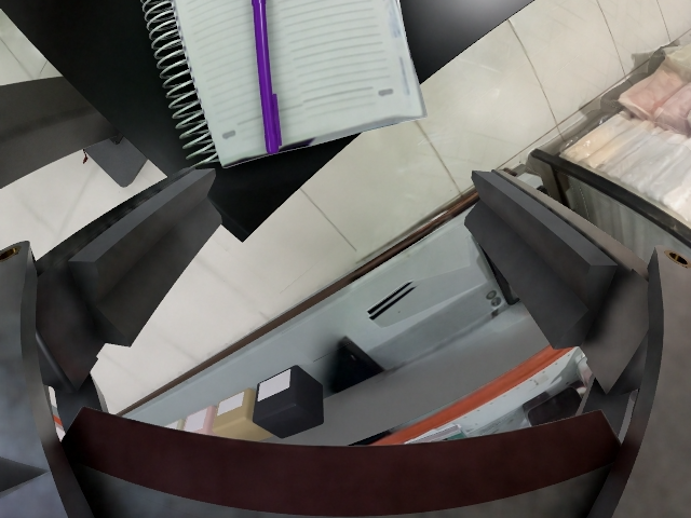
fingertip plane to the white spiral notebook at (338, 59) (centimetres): 10.6
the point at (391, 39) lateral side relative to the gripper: right
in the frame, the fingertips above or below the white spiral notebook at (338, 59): below
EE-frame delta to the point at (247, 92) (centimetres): 6.3 to the left; 3.5 up; 10.1 forward
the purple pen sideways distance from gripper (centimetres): 4.8 to the left
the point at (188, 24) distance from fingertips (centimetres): 16.9
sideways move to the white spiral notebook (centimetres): 0.4 to the left
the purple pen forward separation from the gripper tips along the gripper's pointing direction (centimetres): 9.3
